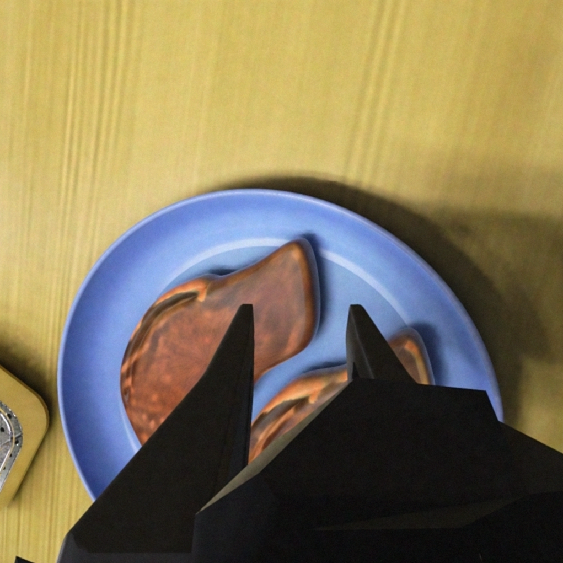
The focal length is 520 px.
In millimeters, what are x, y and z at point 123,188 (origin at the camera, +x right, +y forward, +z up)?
(-82, 271, 48)

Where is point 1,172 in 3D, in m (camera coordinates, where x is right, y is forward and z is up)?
(-0.155, 0.290, 0.060)

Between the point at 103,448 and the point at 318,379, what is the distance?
135mm

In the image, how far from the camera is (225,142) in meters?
0.25

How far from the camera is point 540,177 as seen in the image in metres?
0.22

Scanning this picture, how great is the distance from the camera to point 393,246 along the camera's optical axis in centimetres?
21.7

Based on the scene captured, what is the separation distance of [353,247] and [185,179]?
9.1cm

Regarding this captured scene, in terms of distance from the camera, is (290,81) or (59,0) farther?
(59,0)

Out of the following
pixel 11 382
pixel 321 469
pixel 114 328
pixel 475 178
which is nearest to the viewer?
pixel 321 469

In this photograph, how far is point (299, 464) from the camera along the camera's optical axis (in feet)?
0.06

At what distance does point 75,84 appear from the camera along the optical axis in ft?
0.88

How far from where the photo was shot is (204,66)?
247 mm

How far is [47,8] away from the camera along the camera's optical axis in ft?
0.86

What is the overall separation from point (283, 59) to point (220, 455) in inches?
7.82

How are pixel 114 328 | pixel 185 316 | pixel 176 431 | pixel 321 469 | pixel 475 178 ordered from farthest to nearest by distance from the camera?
pixel 114 328
pixel 185 316
pixel 475 178
pixel 176 431
pixel 321 469

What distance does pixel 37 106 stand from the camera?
0.28m

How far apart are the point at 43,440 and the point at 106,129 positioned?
18.9 centimetres

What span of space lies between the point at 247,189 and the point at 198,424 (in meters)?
0.14

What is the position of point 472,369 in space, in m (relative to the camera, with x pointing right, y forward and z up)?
(0.083, 0.226, -0.038)

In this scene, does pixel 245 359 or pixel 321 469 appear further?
pixel 245 359

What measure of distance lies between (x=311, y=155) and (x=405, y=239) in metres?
0.06

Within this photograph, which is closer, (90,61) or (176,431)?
(176,431)

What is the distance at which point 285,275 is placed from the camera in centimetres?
23.1
